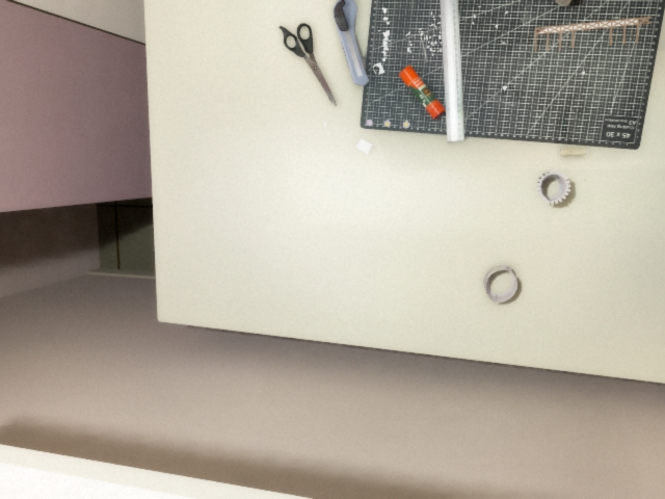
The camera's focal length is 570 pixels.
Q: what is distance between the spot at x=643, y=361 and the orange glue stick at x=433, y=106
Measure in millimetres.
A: Approximately 542 millimeters
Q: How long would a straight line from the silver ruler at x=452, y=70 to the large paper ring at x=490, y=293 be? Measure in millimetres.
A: Approximately 383 millimeters
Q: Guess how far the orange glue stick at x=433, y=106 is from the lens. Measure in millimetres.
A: Approximately 944 millimeters
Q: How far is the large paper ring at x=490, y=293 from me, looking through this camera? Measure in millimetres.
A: Approximately 988 millimeters
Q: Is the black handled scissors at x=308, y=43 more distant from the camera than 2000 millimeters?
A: No
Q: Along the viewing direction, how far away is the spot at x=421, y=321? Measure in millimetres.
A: Approximately 1032 millimeters
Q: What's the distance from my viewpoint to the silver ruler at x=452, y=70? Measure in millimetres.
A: Approximately 945 millimeters
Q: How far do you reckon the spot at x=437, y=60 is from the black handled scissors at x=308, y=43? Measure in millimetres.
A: Approximately 230 millimeters
